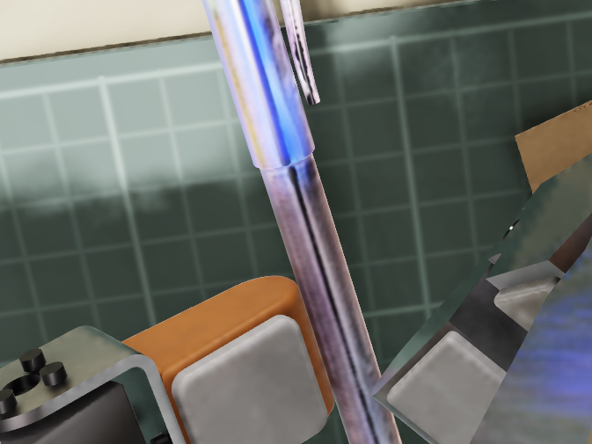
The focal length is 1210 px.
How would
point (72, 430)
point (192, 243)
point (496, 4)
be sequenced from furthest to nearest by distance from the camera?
1. point (192, 243)
2. point (496, 4)
3. point (72, 430)

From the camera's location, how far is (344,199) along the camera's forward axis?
26.2 centimetres

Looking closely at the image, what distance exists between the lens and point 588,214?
0.445 feet

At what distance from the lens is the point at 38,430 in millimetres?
184

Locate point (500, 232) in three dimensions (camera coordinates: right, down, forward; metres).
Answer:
(0.045, 0.002, 0.264)

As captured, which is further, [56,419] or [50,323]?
[50,323]

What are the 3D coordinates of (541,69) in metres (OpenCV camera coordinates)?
(0.052, -0.032, 0.251)

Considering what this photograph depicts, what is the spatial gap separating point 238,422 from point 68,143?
8.7cm

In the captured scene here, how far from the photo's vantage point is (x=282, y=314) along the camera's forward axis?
0.669 ft

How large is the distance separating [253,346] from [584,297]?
0.319ft

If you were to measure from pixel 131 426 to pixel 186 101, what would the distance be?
0.085m

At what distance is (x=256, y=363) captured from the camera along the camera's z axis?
198mm

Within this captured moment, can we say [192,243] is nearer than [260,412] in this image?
No

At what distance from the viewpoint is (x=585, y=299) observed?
0.106m

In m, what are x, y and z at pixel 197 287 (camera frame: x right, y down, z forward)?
(-0.022, 0.014, 0.270)

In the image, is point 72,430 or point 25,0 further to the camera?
point 25,0

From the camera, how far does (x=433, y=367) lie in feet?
0.628

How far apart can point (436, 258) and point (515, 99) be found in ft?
0.130

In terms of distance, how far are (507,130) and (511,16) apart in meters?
0.025

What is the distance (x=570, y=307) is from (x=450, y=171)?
15.2 centimetres

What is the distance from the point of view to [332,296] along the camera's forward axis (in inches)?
8.34

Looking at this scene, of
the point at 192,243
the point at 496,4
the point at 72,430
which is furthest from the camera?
the point at 192,243

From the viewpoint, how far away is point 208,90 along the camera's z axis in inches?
10.01
